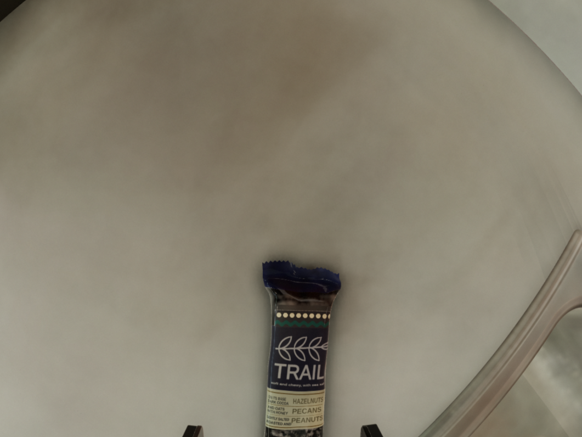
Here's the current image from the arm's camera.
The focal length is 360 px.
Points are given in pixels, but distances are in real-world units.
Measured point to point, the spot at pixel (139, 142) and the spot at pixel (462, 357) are 26 centimetres apart.
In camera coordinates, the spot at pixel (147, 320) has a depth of 21 centimetres.
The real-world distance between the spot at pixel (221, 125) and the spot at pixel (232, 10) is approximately 11 centimetres.
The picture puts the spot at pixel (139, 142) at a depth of 23 centimetres.
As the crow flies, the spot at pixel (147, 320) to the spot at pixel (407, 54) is 27 centimetres.
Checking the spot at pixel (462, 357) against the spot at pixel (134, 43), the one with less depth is the spot at pixel (462, 357).
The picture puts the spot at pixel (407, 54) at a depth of 25 centimetres.
